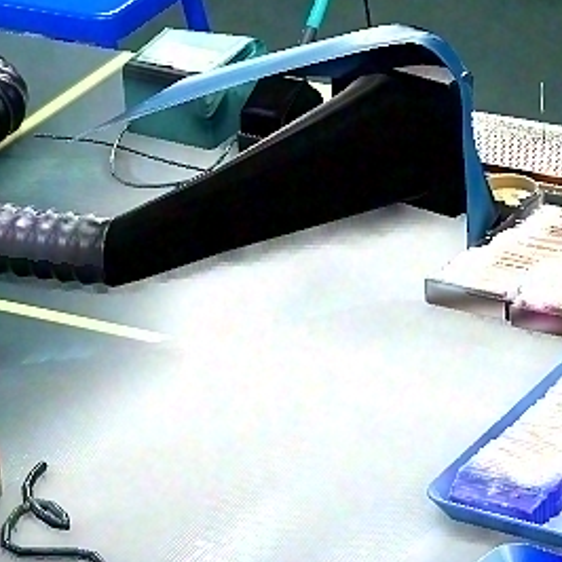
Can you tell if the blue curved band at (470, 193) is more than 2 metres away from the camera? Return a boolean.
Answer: True
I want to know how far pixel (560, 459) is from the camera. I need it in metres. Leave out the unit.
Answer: 3.18
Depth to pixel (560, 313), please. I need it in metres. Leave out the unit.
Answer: 3.46
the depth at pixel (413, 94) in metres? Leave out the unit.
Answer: 3.69
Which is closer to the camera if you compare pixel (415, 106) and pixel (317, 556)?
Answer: pixel (317, 556)
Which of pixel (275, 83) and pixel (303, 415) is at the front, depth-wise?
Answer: pixel (303, 415)
